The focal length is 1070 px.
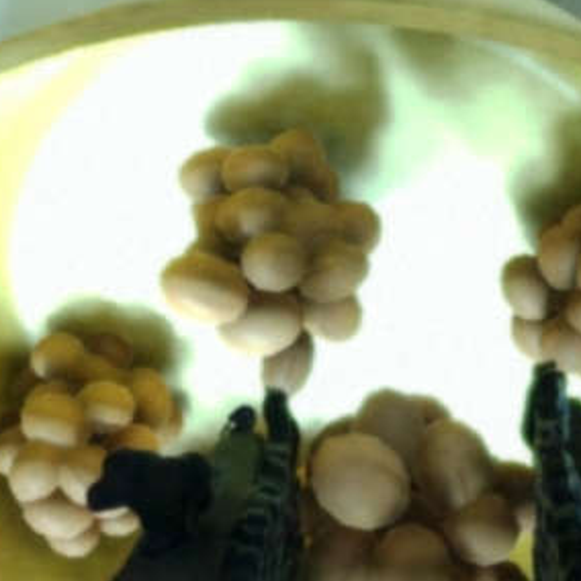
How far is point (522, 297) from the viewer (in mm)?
119

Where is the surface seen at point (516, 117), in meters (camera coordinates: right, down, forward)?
(0.026, -0.020, 0.121)

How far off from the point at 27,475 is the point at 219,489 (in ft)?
0.181

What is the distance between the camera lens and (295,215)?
11.1 cm

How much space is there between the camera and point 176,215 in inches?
5.22

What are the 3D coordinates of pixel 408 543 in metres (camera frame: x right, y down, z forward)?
(0.009, 0.019, 0.084)

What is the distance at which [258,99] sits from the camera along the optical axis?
0.122 meters

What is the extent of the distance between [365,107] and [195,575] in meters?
0.066

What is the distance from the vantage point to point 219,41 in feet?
0.389

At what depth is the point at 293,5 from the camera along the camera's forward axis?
6.8 centimetres

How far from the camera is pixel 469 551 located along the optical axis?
86 mm

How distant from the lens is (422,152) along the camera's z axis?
0.409ft

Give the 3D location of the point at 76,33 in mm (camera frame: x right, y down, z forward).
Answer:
(-14, -17, 71)

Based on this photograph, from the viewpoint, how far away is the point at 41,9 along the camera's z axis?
12.2cm
